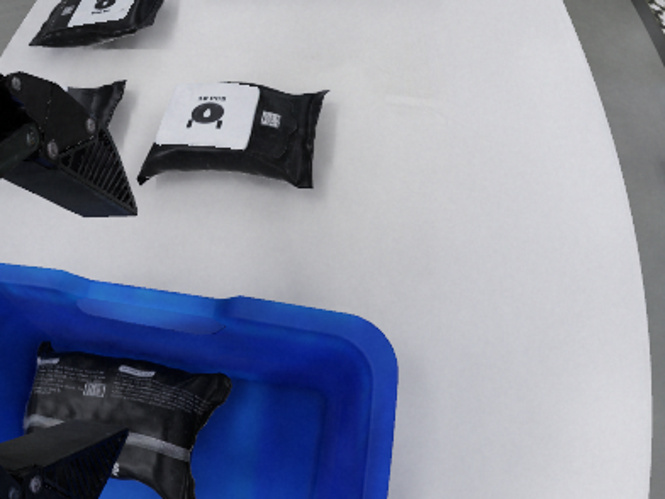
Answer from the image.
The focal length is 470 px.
Operator: What's the range from the camera to the black package @ (194,114)?
1: 145 millimeters
2: 292 millimeters
3: 587 millimeters
4: 72 millimeters
Robot: 2
Operator: Report the depth value at the spot at (363,291).
1: 157 millimeters
2: 85 millimeters
3: 289 millimeters
4: 46 millimeters
Robot: 3
Operator: Range to the spot at (362,21)?
1: 811 millimeters
2: 388 millimeters
Robot: 2
